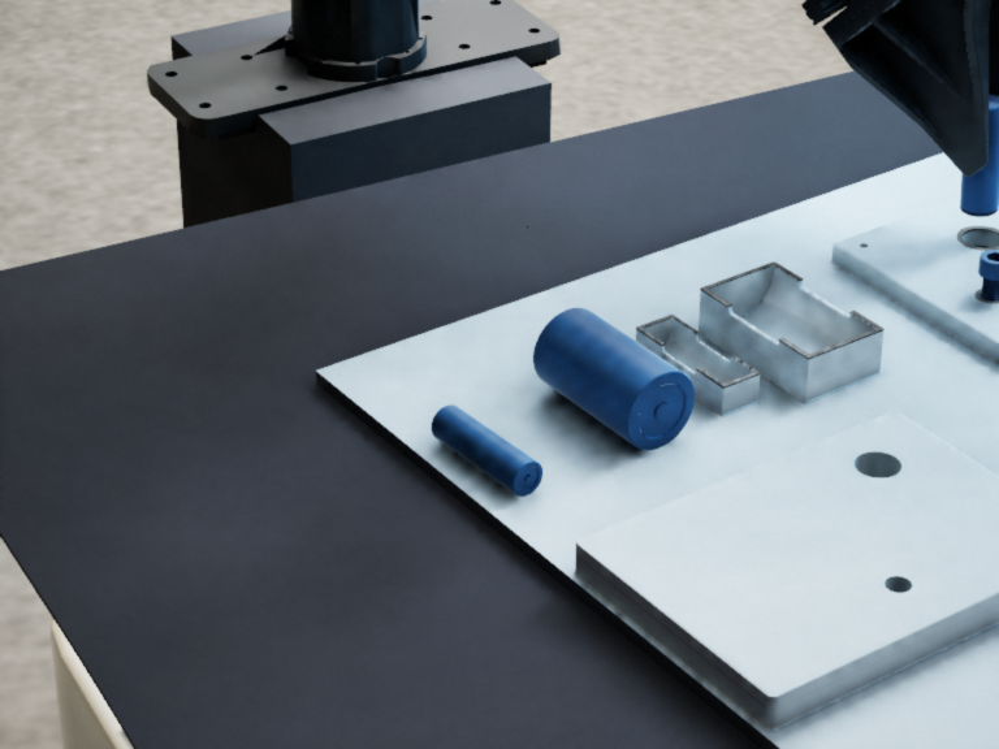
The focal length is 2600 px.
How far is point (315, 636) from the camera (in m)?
0.883
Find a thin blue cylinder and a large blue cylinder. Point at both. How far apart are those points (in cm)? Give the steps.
Thin blue cylinder: pixel (484, 454), depth ≈ 94.9 cm
Large blue cylinder: pixel (580, 372), depth ≈ 97.4 cm
Gap across the image ≈ 4.7 cm
Depth gap = 97.4 − 94.9 = 2.5 cm
Straight-line distance = √(gap across the image² + depth gap²) = √(4.7² + 2.5²) = 5.3 cm
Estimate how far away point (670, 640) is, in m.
0.864
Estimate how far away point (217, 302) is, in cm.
107.7
